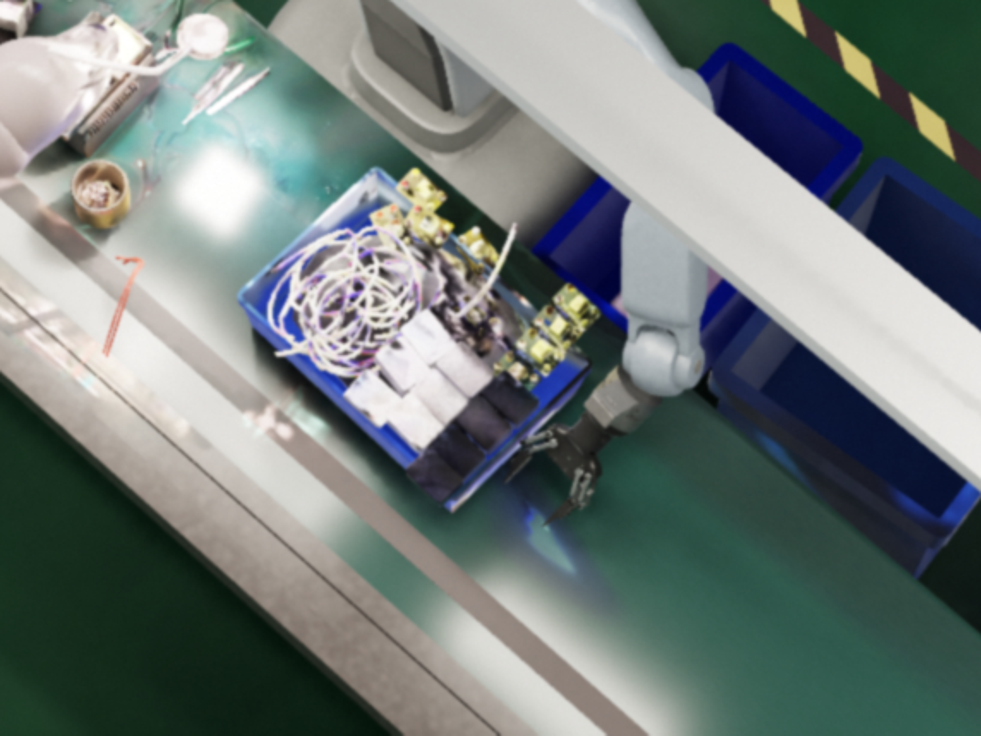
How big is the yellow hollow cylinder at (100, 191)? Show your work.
Real span ≈ 9.4 cm
Opposite edges: (100, 159), (100, 227)
Apparent span = 227 - 159 = 68 px
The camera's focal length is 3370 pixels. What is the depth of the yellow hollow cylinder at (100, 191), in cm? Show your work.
Depth = focal length · real span / apparent span = 3370 · 9.4 / 68 = 465.9 cm
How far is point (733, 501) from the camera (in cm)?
453.3
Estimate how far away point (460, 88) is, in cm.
501.7
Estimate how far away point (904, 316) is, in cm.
338.3
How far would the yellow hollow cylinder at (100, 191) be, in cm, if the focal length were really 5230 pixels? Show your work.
Depth = focal length · real span / apparent span = 5230 · 9.4 / 68 = 723.0 cm
